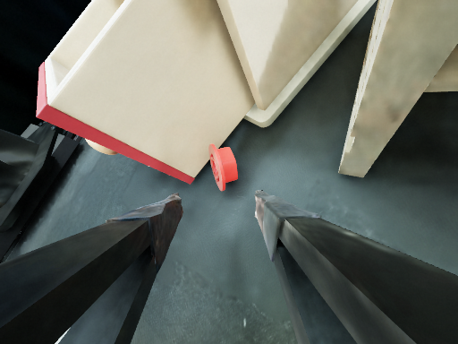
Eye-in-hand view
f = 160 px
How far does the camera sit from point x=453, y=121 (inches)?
3
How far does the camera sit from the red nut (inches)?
4
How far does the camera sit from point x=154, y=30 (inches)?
3
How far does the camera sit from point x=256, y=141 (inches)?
5
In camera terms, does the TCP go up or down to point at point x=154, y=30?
up
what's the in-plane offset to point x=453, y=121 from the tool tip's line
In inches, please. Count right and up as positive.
(5, 1)
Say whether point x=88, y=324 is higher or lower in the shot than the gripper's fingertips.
lower
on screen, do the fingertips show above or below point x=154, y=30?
below
